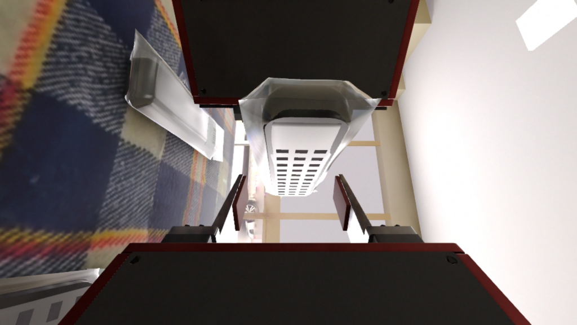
is the camera less than 60 mm away from the packaged remote near (279, 142)
no

What's the distance to the spot at (177, 239) from the camera position in millimetres?
approximately 113 mm

Determine whether the spot at (319, 316) is located at a distance greater than 40 mm from the camera.
yes

